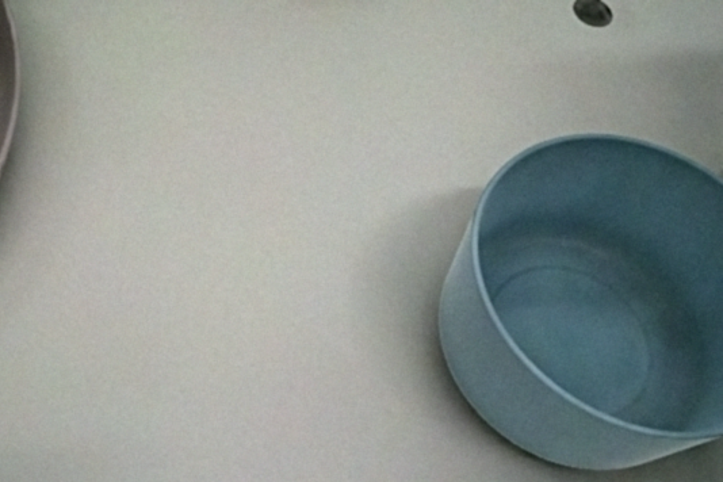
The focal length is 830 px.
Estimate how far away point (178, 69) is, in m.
0.34
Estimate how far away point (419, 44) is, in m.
0.37
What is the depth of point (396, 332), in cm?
30.1
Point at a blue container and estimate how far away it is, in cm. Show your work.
Pixel: (543, 297)
Opposite edges: (580, 134), (580, 468)
Span in the image = 468 - 134 = 334 px
Physical span ≈ 11.3 cm
Depth = focal length × physical span / span in the image = 830 × 11.3 / 334 = 28.1 cm
